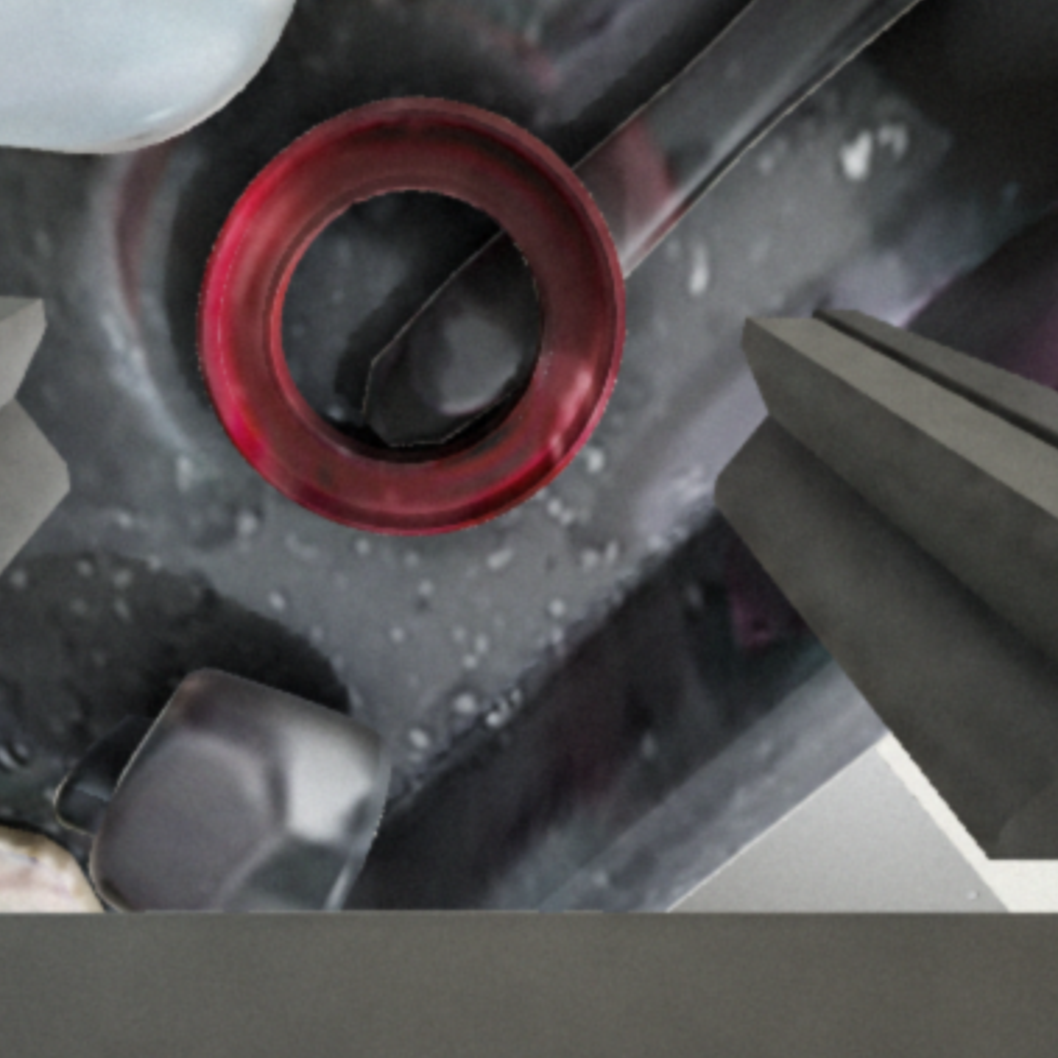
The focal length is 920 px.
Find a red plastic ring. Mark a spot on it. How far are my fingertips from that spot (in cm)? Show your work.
Where the fingertips would meet: pixel (397, 376), depth ≈ 11.0 cm
Red plastic ring: pixel (529, 182), depth ≈ 11.5 cm
Ahead = object depth - fingertip depth = 11.5 - 11.0 = 0.5 cm
Right of the fingertips ≈ 1.6 cm
Down from the fingertips ≈ -2.5 cm
Straight-line distance = sqrt(ahead^2 + right^2 + down^2) = sqrt(0.5^2 + 1.6^2 + (-2.5)^2) = 3.0 cm
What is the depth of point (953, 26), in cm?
11.9
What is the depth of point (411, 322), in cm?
12.6
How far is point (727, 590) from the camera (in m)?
0.142
